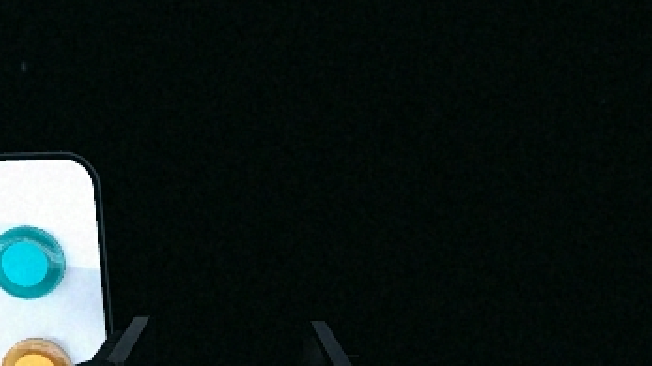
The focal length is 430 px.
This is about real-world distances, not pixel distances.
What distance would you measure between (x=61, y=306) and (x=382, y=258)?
0.136 meters

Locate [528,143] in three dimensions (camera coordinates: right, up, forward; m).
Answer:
(0.077, 0.014, 0.198)

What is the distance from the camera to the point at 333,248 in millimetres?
182

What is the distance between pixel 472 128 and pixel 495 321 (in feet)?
0.270

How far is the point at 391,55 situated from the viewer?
0.184 m

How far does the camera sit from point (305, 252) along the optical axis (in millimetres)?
179

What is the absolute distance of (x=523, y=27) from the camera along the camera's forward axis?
19.5 cm

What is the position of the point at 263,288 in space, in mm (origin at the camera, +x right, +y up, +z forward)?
(-27, -45, 176)

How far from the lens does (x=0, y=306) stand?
14.6 cm

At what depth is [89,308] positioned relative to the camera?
0.507ft

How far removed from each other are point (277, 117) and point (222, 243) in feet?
0.182

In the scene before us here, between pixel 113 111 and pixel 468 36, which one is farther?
pixel 468 36

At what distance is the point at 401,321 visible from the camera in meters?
0.190

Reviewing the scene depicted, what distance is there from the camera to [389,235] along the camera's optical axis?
7.35 inches

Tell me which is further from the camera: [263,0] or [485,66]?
[485,66]

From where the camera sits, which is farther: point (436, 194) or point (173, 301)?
point (436, 194)

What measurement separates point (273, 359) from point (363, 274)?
53 mm
